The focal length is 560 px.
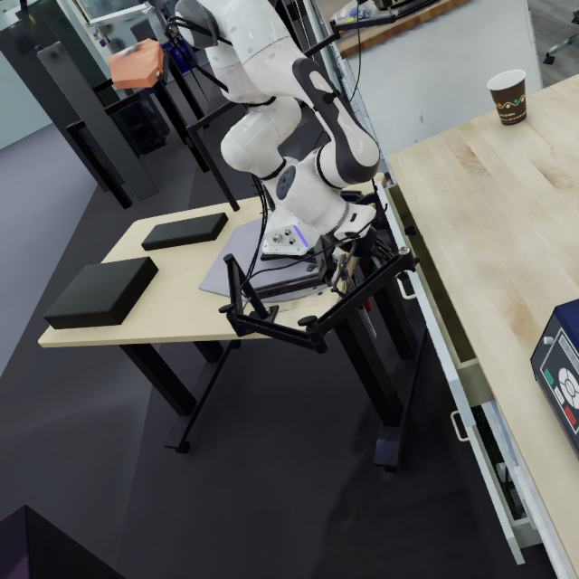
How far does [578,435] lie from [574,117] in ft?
2.993

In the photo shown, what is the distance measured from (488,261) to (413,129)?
1765 mm

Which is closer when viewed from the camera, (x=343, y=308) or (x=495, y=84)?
(x=343, y=308)

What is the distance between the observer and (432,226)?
1223 mm

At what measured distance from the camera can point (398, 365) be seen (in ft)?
6.627

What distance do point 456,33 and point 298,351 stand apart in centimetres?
153.9

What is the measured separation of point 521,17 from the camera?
2.388m

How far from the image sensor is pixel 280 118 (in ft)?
4.520

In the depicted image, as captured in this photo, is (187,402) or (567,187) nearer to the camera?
(567,187)

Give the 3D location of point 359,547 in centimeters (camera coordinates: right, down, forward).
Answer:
(21.1, 77.8, 168.6)

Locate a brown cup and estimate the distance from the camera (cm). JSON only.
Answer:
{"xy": [510, 107], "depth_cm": 135.6}

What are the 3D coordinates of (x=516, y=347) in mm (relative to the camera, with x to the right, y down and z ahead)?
(362, 93, 894)

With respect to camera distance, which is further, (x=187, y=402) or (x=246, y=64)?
(x=187, y=402)

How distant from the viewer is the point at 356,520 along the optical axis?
175.5 centimetres

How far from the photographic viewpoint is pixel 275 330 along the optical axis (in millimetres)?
1042

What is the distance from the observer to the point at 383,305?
6.119ft

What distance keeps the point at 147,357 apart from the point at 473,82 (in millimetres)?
1876

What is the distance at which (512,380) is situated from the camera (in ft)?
2.796
